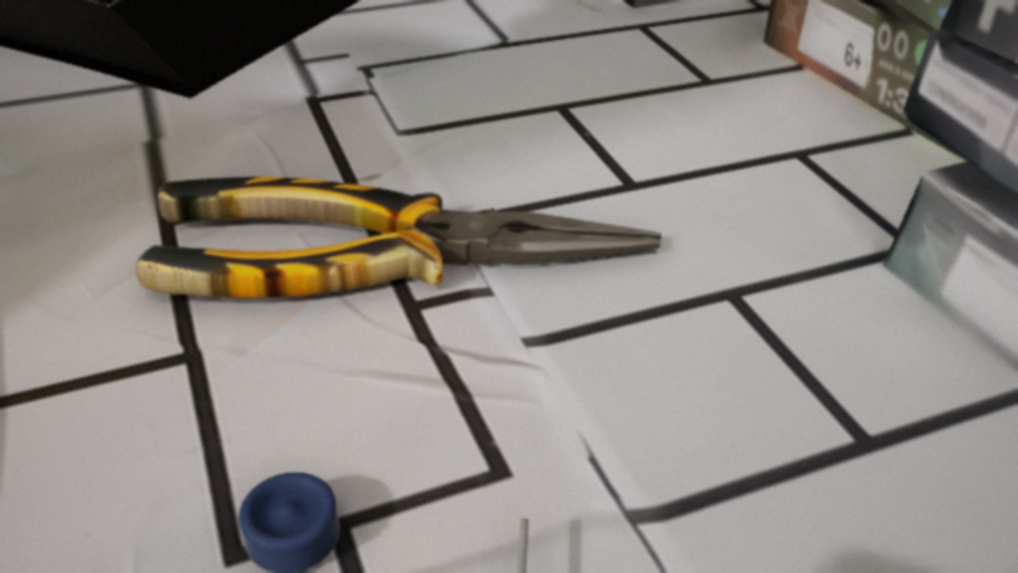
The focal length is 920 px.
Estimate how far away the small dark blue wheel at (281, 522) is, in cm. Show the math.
Real size ≈ 2.2 cm
Endpoints: (238, 522), (338, 522)
Size in the image = 338 − 238 = 100 px
Distance from the camera = focal length × real size / size in the image = 920 × 2.2 / 100 = 20.2 cm
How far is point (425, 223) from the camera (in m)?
0.296
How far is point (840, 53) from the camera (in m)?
0.397
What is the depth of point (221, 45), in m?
0.392
